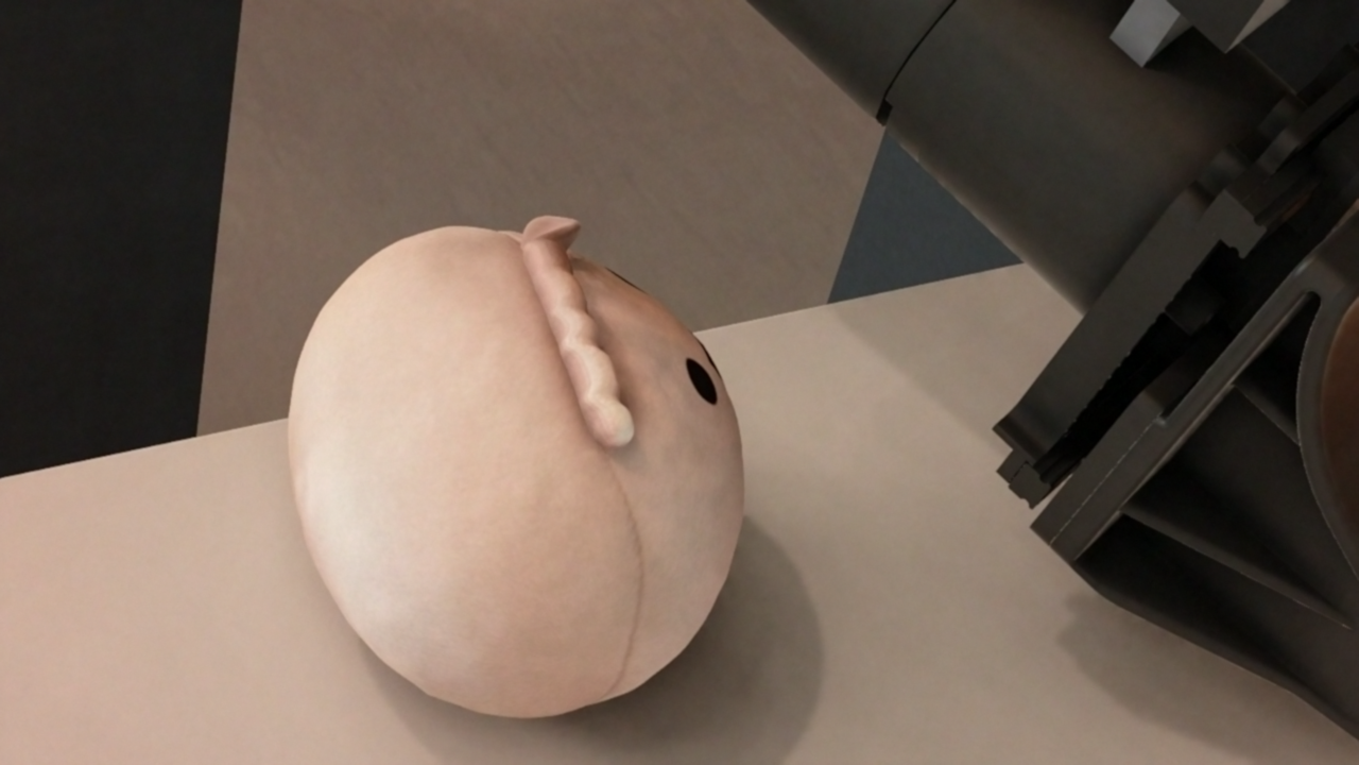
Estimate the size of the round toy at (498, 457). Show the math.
True size ≈ 8.9 cm
Edge pixels: (334, 293), (686, 645)
Size in the image = √((686 - 334)² + (645 - 293)²) = 498 px
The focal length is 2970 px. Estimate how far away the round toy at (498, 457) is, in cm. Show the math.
Distance from the camera = focal length · true size / size in the image = 2970 · 8.9 / 498 = 53.1 cm
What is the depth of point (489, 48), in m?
1.795
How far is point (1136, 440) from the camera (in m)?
0.531
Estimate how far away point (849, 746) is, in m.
0.569
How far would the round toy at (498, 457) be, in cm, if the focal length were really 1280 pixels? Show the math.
Distance from the camera = focal length · true size / size in the image = 1280 · 8.9 / 498 = 22.9 cm
